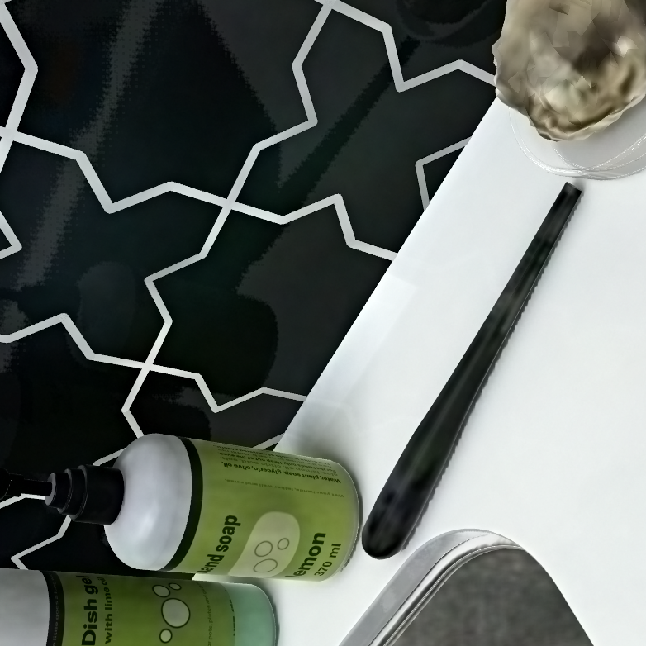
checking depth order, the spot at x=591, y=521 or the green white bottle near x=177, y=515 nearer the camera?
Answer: That's the spot at x=591, y=521.
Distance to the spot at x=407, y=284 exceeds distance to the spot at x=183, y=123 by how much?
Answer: That's about 74 millimetres.
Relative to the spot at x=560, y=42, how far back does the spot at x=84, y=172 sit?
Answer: Something like 60 millimetres.
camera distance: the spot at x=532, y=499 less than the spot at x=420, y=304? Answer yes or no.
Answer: yes
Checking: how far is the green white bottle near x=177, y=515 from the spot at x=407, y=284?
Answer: I get 175 millimetres.
